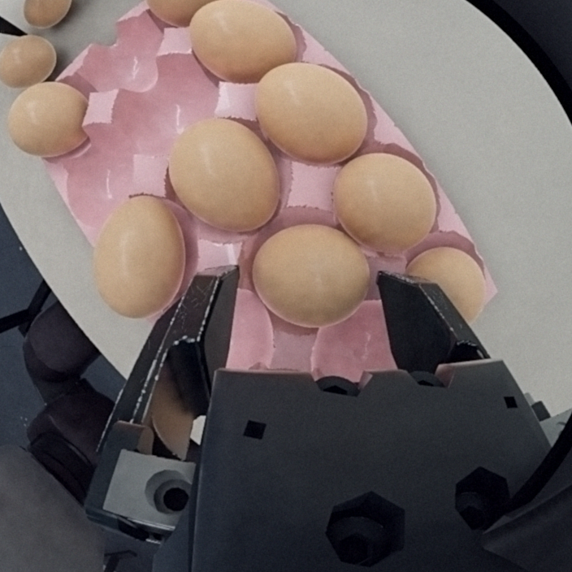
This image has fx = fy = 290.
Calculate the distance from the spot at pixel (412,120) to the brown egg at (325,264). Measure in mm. about 107 mm
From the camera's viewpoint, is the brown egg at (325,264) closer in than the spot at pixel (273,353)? yes
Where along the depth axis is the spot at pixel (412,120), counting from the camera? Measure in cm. about 12.9 cm
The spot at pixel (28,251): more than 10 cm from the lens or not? yes
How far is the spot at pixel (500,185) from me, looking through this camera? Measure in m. about 0.136 m
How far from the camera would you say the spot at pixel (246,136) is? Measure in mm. about 91 mm
